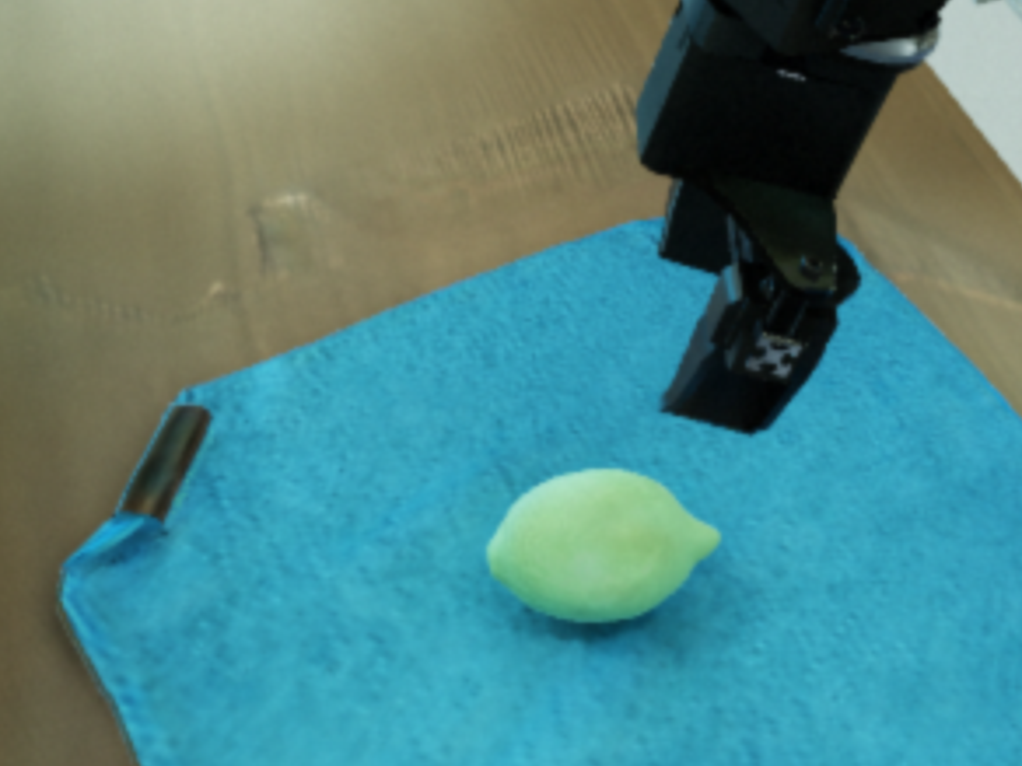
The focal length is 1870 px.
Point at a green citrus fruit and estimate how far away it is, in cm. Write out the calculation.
Location: (614, 536)
Endpoints: (529, 492), (663, 601)
Size in pixels = √((663 − 529)² + (601 − 492)²) = 173 px
Actual size ≈ 4.8 cm
Depth = focal length × actual size ÷ size in pixels = 1870 × 4.8 ÷ 173 = 51.9 cm
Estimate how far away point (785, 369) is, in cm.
43.0
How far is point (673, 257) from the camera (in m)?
0.510
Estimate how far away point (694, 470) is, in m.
0.585
